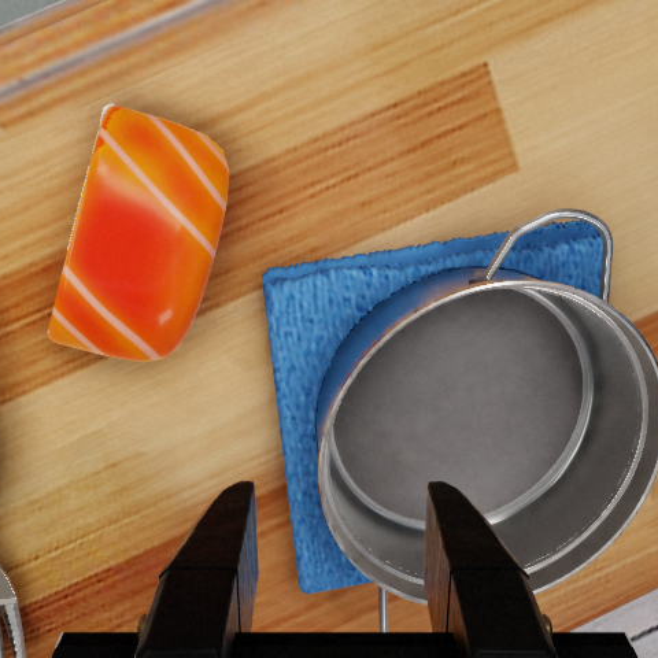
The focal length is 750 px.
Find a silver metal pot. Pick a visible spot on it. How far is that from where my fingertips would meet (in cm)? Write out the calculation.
Where the fingertips would meet: at (340, 533), depth ~ 16.8 cm
Silver metal pot: at (473, 392), depth ~ 23.0 cm
Ahead = object depth - fingertip depth = 23.0 - 16.8 = 6.2 cm
Right of the fingertips ~ 4.2 cm
Down from the fingertips ~ -2.6 cm
Total distance = sqrt(ahead**2 + right**2 + down**2) = sqrt(6.2**2 + 4.2**2 + (-2.6)**2) = 7.9 cm
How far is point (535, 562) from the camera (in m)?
0.227
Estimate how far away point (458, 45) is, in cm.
19.6
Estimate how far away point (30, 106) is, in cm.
17.9
